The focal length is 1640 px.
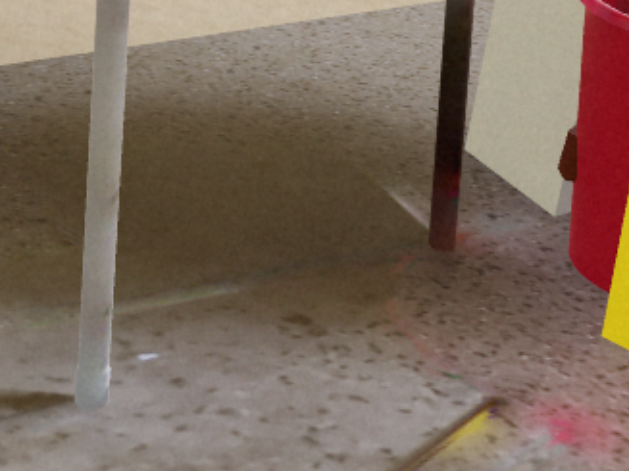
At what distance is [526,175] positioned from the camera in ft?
5.33

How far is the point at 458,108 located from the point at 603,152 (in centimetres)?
13.1

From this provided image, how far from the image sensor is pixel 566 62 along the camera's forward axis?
1555mm

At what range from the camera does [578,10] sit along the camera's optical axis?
153.5 centimetres

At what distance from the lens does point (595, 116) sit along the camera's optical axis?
55.12 inches

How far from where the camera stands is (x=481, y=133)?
1690mm

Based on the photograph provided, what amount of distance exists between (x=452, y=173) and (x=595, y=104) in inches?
5.63

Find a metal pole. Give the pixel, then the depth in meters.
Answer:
(449,147), 1.441 meters

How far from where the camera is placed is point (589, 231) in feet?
4.73

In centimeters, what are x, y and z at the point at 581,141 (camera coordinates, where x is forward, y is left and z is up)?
(143.5, -23.6, 8.3)

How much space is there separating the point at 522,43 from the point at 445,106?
8.88 inches

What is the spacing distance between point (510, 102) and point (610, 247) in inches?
10.62

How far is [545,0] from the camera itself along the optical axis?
1.58 m

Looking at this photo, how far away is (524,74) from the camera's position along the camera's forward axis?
5.307 feet

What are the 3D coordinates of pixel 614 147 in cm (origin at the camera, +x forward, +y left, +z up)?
(138.4, -25.6, 7.5)
